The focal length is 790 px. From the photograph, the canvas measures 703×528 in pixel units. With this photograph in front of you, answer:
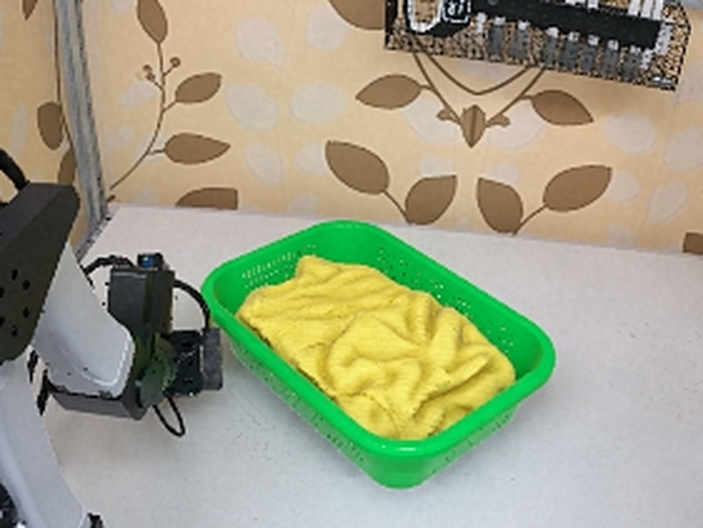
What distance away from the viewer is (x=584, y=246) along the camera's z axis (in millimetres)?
1169

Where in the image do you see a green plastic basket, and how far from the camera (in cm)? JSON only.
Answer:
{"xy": [231, 291], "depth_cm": 93.9}

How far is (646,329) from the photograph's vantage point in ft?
3.281

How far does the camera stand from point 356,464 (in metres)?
0.787

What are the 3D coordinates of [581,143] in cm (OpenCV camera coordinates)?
(33.8, -18.1, 112.1)

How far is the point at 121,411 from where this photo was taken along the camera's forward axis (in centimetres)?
61.2

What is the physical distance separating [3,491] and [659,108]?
0.982m

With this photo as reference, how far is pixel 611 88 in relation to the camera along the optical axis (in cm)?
106.7

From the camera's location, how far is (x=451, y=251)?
114.7 centimetres

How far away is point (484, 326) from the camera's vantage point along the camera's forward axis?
2.919ft

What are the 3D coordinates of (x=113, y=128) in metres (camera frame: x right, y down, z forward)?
(-0.382, -0.220, 1.216)

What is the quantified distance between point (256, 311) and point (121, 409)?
0.263m

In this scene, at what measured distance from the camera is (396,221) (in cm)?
124.2
